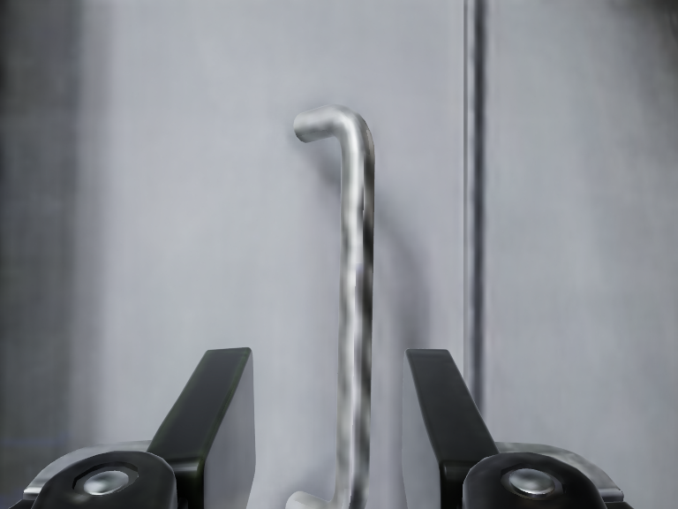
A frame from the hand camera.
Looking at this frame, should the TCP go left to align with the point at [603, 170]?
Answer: no
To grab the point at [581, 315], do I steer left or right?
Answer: Right for the point at [581, 315].
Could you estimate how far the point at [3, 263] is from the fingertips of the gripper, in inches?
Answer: I estimate 3.1 inches.
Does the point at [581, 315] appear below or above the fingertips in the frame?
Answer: The point at [581, 315] appears above the fingertips in the frame.
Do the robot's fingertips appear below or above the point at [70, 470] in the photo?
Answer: The robot's fingertips appear above the point at [70, 470] in the photo.
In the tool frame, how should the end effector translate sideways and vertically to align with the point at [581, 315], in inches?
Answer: Shift 4.3 inches right and 1.7 inches down.
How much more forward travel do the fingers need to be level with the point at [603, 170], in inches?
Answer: Close to 8.5 inches.
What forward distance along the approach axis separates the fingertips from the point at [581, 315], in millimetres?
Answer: Approx. 186 millimetres.
